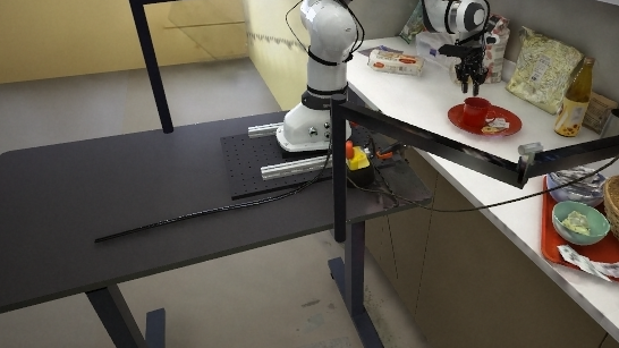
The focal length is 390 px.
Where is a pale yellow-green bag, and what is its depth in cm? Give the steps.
Position in the image: (554, 61)
Endpoints: (526, 101), (554, 38)
Size in the image = √((554 - 526)² + (101 - 38)²) = 69 px
Physical size ≈ 25.7 cm
Depth = focal length · physical size / size in the image = 390 · 25.7 / 69 = 145.3 cm
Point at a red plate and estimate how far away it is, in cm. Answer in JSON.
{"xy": [458, 115], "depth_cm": 145.8}
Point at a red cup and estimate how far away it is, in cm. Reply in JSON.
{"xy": [478, 109], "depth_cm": 135.3}
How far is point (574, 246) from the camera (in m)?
0.91
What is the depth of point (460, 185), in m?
1.12
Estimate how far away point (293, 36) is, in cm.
267.9
